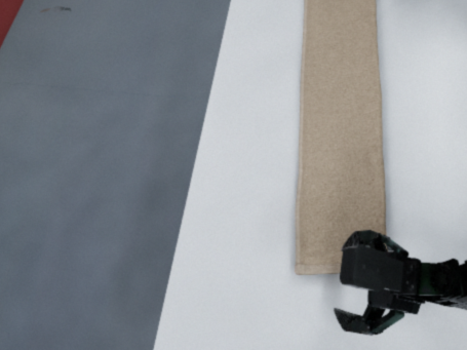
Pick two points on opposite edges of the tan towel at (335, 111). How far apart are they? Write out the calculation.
Physical size ~ 17.0 cm
Endpoints: (299, 111), (381, 111)
Size in pixels = 381 - 299 = 82 px
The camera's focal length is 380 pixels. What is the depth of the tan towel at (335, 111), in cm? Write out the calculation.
Distance from the camera = focal length * physical size / size in pixels = 380 * 17.0 / 82 = 78.8 cm
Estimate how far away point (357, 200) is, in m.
0.728
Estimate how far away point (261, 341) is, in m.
0.664
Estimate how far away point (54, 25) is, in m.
2.092
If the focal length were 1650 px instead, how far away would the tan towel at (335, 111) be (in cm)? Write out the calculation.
Distance from the camera = focal length * physical size / size in pixels = 1650 * 17.0 / 82 = 342.1 cm
